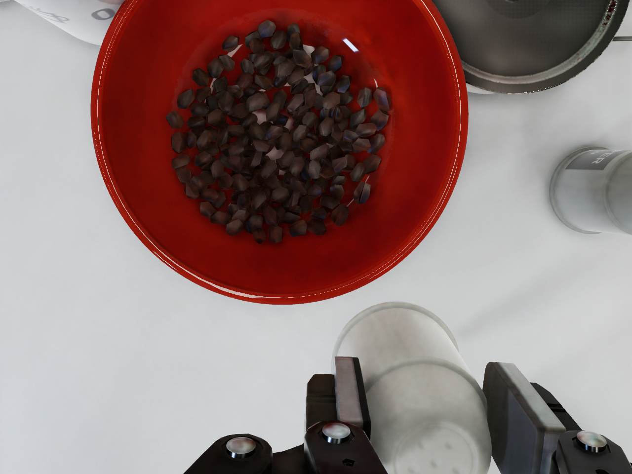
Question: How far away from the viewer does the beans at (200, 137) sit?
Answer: 0.296 meters

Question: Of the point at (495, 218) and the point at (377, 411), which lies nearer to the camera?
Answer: The point at (377, 411)

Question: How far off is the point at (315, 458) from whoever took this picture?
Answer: 0.108 meters

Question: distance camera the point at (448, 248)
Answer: 0.319 meters

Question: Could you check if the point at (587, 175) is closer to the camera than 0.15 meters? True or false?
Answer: False

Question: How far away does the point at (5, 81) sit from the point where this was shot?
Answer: 0.309 meters

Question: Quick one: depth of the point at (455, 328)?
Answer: 0.323 meters

